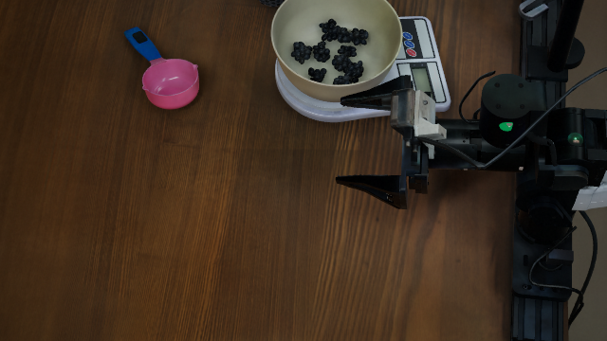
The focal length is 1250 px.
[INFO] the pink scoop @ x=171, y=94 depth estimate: 1.7 meters.
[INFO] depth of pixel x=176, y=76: 1.7 meters.
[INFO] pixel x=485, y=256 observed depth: 1.5 meters.
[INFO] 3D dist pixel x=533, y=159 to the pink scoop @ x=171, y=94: 0.5 meters.
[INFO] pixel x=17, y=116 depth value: 1.6 meters.
